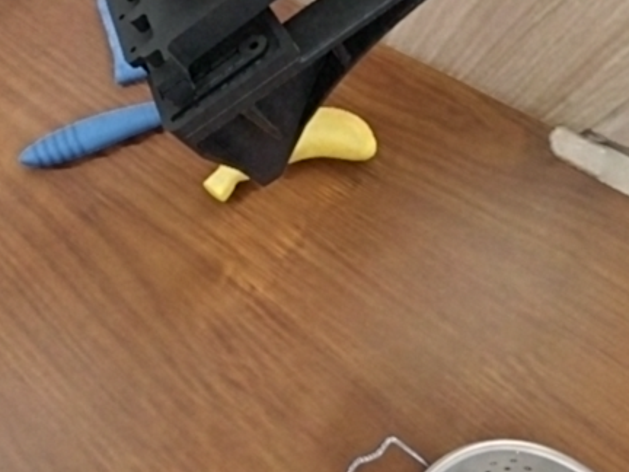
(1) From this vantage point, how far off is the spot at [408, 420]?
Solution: 213 mm
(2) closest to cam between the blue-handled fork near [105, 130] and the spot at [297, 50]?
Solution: the spot at [297, 50]
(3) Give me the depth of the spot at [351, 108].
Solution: 305 mm
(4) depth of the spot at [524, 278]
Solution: 250 mm
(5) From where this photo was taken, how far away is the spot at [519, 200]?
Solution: 275 mm
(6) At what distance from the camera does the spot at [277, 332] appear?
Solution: 228 mm
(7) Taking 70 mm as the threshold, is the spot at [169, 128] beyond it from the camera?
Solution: yes
